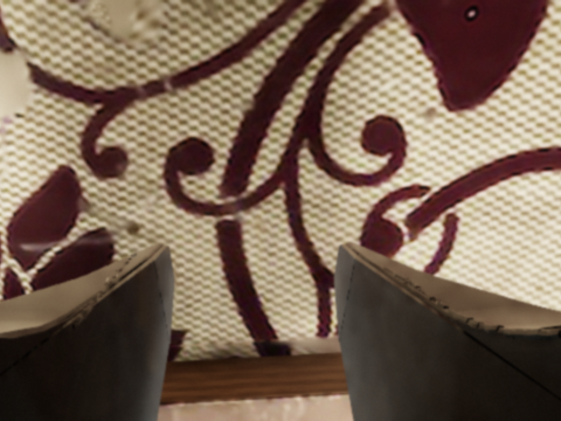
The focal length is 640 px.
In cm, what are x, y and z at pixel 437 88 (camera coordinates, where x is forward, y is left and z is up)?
(17.1, -4.1, 3.2)

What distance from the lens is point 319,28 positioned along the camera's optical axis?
159 millimetres

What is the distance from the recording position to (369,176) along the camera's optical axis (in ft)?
0.60

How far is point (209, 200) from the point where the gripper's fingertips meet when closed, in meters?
0.06

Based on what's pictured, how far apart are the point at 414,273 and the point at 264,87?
9.1 cm

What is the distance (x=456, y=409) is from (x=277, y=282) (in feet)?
0.44

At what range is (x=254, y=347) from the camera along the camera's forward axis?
205 millimetres

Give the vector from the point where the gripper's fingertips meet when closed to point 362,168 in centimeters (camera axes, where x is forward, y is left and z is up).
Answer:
(5.8, -2.8, 1.7)

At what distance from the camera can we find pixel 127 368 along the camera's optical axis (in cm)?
8.8

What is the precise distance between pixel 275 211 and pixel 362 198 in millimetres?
25

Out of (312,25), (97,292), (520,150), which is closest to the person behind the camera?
(97,292)

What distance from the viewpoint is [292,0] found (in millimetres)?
155

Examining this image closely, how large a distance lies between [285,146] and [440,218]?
0.05 meters

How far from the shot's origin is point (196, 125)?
0.17 metres

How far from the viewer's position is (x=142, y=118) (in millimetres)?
170

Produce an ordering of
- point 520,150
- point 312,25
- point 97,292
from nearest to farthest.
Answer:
1. point 97,292
2. point 312,25
3. point 520,150

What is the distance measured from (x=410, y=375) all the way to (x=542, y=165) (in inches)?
4.94

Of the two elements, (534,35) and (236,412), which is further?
(236,412)

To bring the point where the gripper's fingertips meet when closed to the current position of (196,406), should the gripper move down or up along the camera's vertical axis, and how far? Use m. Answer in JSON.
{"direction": "down", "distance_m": 0.053}

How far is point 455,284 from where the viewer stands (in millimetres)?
80

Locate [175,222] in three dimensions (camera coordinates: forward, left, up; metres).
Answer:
(0.185, 0.030, -0.004)

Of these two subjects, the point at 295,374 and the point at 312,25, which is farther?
the point at 295,374

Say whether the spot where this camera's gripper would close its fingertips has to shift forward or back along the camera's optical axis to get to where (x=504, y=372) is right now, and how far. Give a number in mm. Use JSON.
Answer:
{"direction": "back", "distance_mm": 72}

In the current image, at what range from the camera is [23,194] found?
179mm

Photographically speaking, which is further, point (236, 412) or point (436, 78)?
point (236, 412)

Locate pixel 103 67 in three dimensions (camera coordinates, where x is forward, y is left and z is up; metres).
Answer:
(0.164, 0.046, 0.037)
